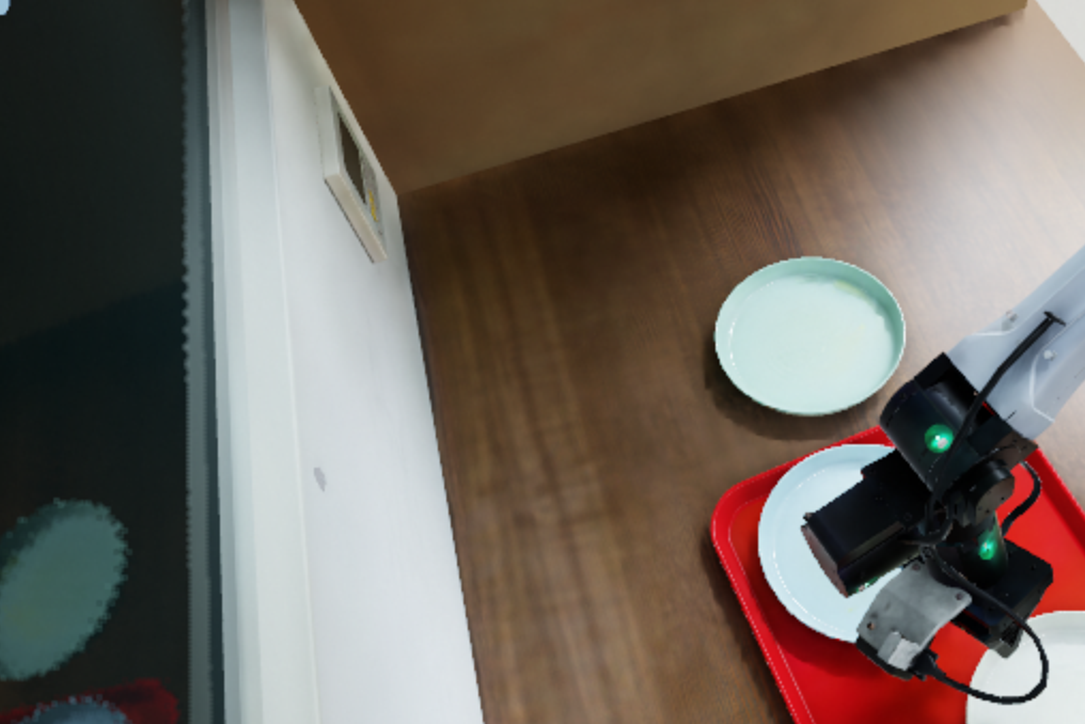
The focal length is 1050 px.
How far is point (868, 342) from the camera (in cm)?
103.8
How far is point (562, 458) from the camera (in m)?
1.023
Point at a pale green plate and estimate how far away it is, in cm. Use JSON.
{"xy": [853, 344], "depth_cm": 103.9}
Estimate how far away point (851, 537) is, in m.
0.672
